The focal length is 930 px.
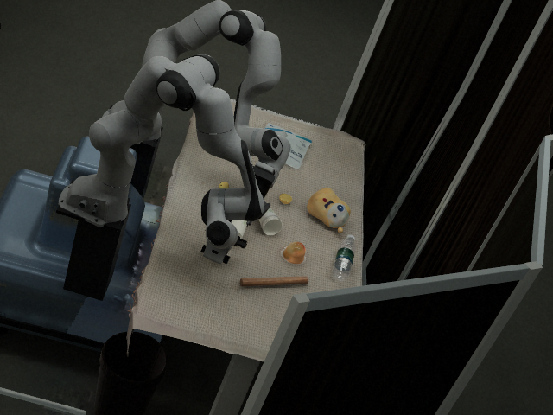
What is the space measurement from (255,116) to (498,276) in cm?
220.4

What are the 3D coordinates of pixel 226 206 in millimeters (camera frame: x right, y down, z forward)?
(-147, -4, 2742)

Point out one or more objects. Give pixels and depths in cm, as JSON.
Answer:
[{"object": "clear plastic bottle", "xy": [343, 250], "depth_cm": 317.0}, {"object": "yellow plush toy", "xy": [316, 207], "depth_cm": 330.4}, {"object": "brown wooden stick", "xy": [265, 281], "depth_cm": 298.4}]

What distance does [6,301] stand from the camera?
10.687ft

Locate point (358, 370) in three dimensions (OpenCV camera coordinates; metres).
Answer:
(0.149, 0.297, 1.695)

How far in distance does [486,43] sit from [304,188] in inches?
35.21

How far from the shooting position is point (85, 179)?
9.821 ft

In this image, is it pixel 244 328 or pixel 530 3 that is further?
pixel 530 3

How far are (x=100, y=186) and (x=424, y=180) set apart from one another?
1454 mm

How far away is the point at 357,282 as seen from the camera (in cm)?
315.8

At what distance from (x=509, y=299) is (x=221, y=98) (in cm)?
112.7

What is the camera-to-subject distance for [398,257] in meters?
3.762

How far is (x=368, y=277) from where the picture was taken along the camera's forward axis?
163.85 inches

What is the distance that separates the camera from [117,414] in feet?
10.580

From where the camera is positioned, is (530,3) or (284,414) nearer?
(284,414)

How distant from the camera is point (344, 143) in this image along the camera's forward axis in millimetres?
3809

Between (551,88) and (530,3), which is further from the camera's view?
(530,3)

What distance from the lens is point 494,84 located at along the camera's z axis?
3244mm
